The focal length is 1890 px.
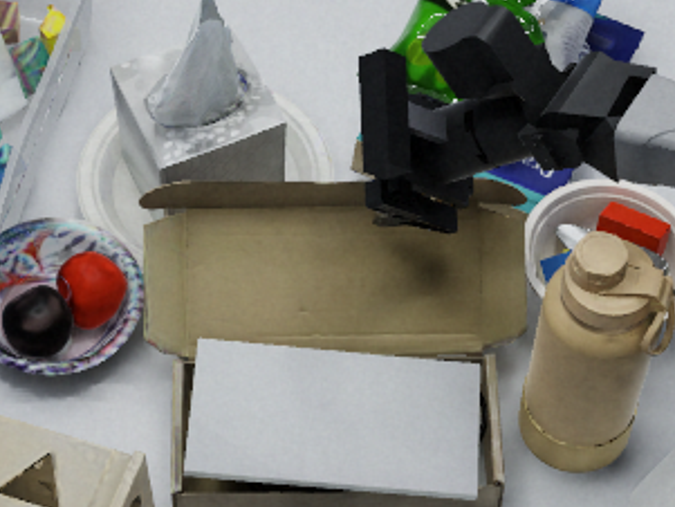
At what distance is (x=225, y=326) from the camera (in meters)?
1.556

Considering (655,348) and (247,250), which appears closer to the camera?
(655,348)

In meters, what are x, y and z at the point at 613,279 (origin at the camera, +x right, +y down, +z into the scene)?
(0.199, 0.019, 1.352)

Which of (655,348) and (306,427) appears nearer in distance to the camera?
(655,348)

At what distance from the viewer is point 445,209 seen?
58.36 inches

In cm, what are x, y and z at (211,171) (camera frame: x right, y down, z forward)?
(-10.4, -6.8, 158.2)

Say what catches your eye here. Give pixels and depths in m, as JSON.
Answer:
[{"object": "red toy tomato", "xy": [86, 288], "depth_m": 1.572}, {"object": "beige water bottle", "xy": [595, 369], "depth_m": 1.401}, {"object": "white rectangular slab", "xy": [256, 418], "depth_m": 1.496}]

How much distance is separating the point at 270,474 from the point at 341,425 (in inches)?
2.80

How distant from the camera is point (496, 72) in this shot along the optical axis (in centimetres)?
134.5

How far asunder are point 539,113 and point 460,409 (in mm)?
281

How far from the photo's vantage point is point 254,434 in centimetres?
148.9

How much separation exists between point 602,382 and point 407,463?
0.574ft

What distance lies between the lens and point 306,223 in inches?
61.54

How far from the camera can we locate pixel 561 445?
1508 mm

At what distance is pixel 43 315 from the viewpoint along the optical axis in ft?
5.107

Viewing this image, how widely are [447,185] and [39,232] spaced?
0.383 meters

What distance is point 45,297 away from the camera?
156.6cm
